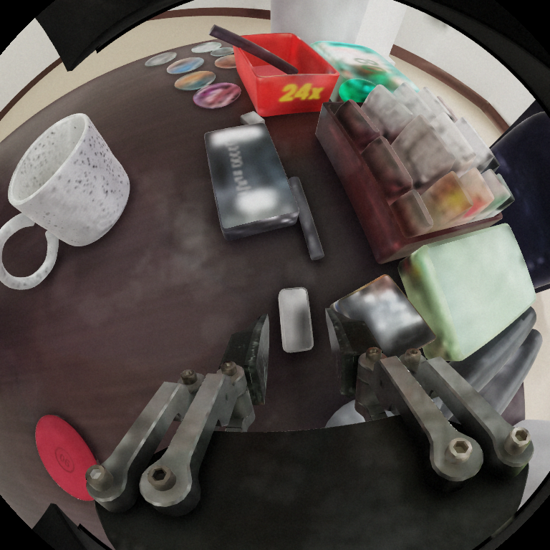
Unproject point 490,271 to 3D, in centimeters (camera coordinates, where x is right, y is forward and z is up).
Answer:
(17.2, 14.0, 0.3)

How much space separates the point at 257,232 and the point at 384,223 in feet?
0.30

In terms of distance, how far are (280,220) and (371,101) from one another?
0.14 m

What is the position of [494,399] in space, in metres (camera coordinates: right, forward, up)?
(0.170, 0.114, -0.096)

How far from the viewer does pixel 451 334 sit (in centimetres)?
12.6

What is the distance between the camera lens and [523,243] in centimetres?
31.7

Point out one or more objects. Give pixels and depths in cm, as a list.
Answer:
- reddish-brown tray (359, 175): 16.5 cm
- white speckled mug (66, 172): 10.7 cm
- short grey pen (309, 233): 17.3 cm
- red round coaster (74, 452): 11.6 cm
- purple coaster (216, 99): 22.8 cm
- eraser (292, 324): 15.1 cm

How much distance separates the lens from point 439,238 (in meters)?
0.15

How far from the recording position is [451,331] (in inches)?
4.97

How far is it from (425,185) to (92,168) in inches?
9.65

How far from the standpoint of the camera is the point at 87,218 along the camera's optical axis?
14.7 cm

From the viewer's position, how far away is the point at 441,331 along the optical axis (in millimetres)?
135

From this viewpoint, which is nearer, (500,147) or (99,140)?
(99,140)

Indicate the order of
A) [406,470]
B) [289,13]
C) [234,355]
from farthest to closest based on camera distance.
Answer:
[289,13] > [234,355] > [406,470]

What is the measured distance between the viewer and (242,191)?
0.17m

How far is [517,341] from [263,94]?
32.6 centimetres

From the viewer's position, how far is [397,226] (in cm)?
14.3
